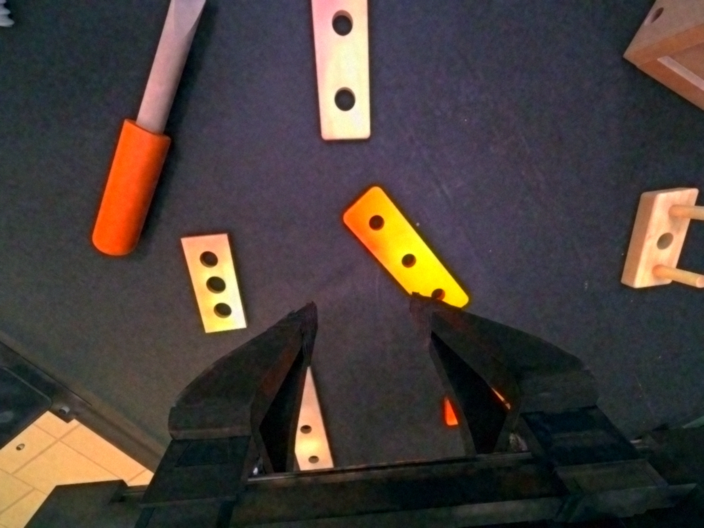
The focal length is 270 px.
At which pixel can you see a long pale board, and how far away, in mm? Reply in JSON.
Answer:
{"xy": [352, 59], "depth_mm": 152}

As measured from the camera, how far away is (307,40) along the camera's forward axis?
152 millimetres

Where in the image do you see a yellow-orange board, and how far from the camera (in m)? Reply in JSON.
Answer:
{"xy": [428, 273], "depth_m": 0.195}

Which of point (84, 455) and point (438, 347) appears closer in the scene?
point (438, 347)

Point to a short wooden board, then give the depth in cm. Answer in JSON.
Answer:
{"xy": [233, 289], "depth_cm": 19.1}

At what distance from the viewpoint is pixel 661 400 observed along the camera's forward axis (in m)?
0.260

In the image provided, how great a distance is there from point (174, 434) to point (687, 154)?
318mm

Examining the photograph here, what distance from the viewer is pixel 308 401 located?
0.225m

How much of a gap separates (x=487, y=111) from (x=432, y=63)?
4.5 cm

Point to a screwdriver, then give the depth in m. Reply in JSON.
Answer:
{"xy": [140, 159], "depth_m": 0.147}

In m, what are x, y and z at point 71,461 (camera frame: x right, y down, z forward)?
(-1.221, 0.859, 1.197)

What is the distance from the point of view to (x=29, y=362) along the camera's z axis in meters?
0.203

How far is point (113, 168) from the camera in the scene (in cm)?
14.8

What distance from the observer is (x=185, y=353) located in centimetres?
20.9

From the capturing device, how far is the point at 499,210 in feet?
0.625

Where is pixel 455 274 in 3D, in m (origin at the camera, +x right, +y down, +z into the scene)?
(0.077, 0.008, 0.204)

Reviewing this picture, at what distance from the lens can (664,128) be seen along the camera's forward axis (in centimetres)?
18.1

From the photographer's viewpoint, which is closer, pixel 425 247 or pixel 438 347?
pixel 438 347

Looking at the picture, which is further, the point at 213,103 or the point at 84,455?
the point at 84,455

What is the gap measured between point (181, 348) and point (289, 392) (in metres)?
0.146

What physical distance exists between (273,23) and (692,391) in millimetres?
456
